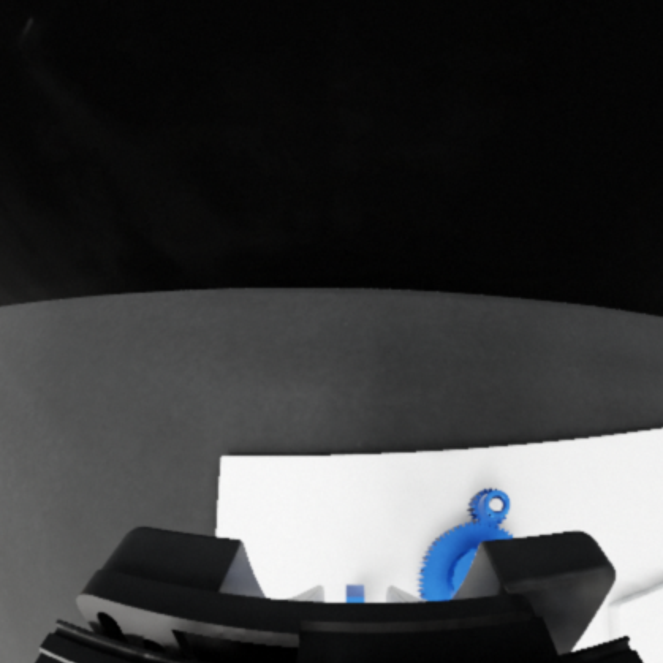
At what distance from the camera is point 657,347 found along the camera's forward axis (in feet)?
0.840

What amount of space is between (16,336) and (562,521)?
0.473m

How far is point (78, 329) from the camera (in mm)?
287

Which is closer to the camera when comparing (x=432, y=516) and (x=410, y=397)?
(x=432, y=516)

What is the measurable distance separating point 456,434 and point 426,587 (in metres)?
0.097

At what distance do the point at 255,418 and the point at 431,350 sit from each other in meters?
0.127

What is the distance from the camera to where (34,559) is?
0.581 feet

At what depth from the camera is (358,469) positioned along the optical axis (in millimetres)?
209

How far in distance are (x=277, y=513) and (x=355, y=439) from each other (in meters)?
0.065

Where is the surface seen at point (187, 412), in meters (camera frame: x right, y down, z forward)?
(-0.096, 0.052, 0.240)

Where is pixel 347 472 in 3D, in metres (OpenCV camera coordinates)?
(0.009, 0.079, 0.208)

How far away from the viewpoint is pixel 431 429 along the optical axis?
0.745 feet

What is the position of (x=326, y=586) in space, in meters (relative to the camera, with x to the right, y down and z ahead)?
(-0.004, 0.133, 0.171)

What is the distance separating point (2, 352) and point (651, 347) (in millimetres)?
600

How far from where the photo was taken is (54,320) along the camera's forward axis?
11.67 inches

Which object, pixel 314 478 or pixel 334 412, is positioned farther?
pixel 334 412

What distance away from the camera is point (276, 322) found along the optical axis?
0.279m

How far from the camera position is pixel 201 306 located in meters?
0.292

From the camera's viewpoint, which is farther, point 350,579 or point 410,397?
point 410,397

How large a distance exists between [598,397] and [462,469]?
0.128m

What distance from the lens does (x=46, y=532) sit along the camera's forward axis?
18.9 centimetres
